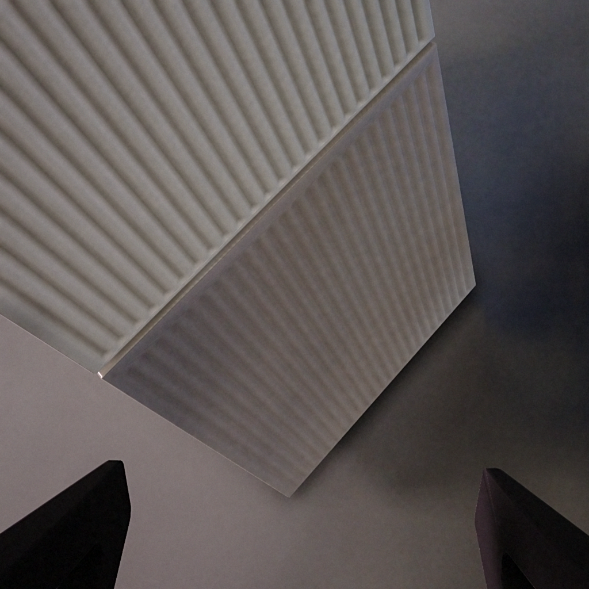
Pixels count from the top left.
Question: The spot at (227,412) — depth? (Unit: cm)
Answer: 20.4 centimetres

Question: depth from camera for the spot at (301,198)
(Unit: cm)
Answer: 17.3 centimetres

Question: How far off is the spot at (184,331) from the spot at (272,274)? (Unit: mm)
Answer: 35 millimetres

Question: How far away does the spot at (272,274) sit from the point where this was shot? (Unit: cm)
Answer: 18.3 centimetres

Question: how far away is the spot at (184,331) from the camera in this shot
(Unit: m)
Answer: 0.169 metres

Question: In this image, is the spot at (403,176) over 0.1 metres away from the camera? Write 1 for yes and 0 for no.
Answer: 1

